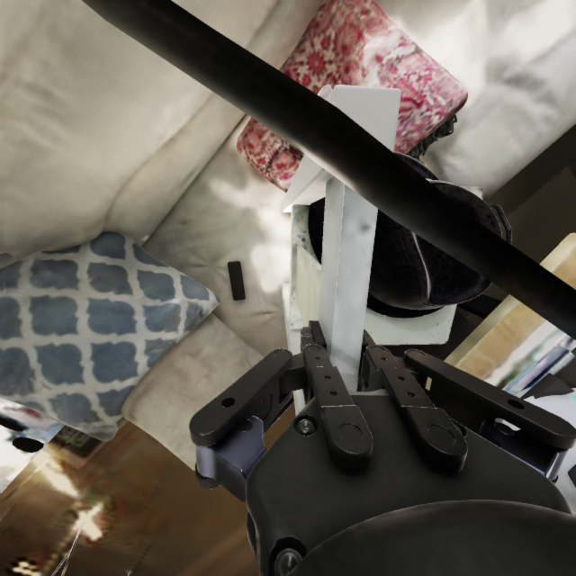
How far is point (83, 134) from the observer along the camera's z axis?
0.34 metres

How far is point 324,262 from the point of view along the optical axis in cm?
14.3

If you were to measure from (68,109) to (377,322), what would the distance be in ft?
1.82

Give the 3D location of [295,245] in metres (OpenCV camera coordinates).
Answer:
(0.012, -0.065, 0.348)

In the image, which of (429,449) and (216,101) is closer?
(429,449)

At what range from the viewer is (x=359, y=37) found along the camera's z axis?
44.8 cm

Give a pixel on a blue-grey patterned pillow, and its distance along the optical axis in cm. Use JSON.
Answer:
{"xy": [117, 304], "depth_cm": 48.0}

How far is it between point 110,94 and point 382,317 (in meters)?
0.54

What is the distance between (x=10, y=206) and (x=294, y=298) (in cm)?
44.9

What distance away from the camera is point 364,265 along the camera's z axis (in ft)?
0.37

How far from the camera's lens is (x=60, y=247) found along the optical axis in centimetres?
47.5

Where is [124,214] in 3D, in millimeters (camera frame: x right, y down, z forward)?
(-378, -170, 526)

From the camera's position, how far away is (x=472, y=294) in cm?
28.6

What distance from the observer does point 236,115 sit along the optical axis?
1.834 ft

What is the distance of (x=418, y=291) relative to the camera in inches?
10.81

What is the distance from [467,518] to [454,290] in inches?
12.49

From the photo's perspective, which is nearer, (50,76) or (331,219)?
(331,219)

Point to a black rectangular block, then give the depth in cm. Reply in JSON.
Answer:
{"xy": [233, 268], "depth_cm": 67.9}

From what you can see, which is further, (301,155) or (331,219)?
(301,155)
